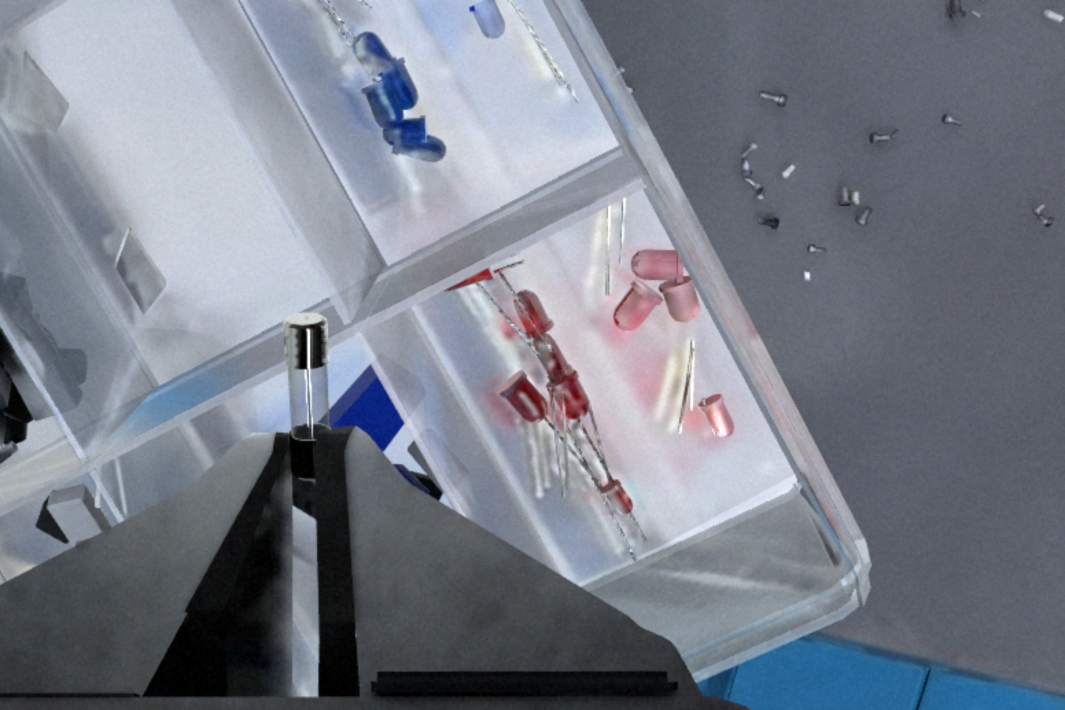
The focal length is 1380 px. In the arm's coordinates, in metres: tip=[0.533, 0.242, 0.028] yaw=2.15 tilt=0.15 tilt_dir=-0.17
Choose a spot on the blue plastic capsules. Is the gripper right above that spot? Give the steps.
Blue plastic capsules: at (417, 143)
Where the gripper would land: (362, 384)
Gap right in the picture ≈ 0.009 m
Gap up in the picture ≈ 0.039 m
Picture right, in the arm's axes = (cos(yaw), sin(yaw)) = (cos(2.15), sin(2.15)) = (-0.547, 0.837)
Picture up, in the arm's axes = (-sin(yaw), cos(yaw)) = (-0.837, -0.547)
Move = gap right · picture right + gap up · picture up = 0.009 · (-0.547, 0.837) + 0.039 · (-0.837, -0.547) = (-0.038, -0.014) m
Target = tip + move = (0.533, 0.242) + (-0.038, -0.014) = (0.495, 0.228) m
Distance to move = √((-0.038)² + (-0.014)²) = 0.040 m
Lined up (within 0.02 m)? 0.040 ≥ 0.02, so no
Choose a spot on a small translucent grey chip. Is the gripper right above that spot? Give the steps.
Small translucent grey chip: at (143, 268)
Where the gripper would land: (362, 384)
Gap right in the picture ≈ -0.038 m
Gap up in the picture ≈ 0.017 m
Picture right, in the arm's axes = (cos(yaw), sin(yaw)) = (cos(2.15), sin(2.15)) = (-0.547, 0.837)
Picture up, in the arm's axes = (-sin(yaw), cos(yaw)) = (-0.837, -0.547)
Move = gap right · picture right + gap up · picture up = -0.038 · (-0.547, 0.837) + 0.017 · (-0.837, -0.547) = (0.007, -0.041) m
Target = tip + move = (0.533, 0.242) + (0.007, -0.041) = (0.540, 0.201) m
Distance to move = √(0.007² + (-0.041)²) = 0.042 m
Lined up (within 0.02 m)? 0.042 ≥ 0.02, so no
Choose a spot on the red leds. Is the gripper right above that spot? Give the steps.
Red leds: at (515, 393)
Where the gripper would land: (362, 384)
Gap right in the picture ≈ 0.025 m
Gap up in the picture ≈ -0.002 m
Picture right, in the arm's axes = (cos(yaw), sin(yaw)) = (cos(2.15), sin(2.15)) = (-0.547, 0.837)
Picture up, in the arm's axes = (-sin(yaw), cos(yaw)) = (-0.837, -0.547)
Move = gap right · picture right + gap up · picture up = 0.025 · (-0.547, 0.837) + (-0.002) · (-0.837, -0.547) = (-0.012, 0.022) m
Target = tip + move = (0.533, 0.242) + (-0.012, 0.022) = (0.521, 0.264) m
Distance to move = √((-0.012)² + 0.022²) = 0.025 m
Lined up (within 0.02 m)? 0.025 ≥ 0.02, so no
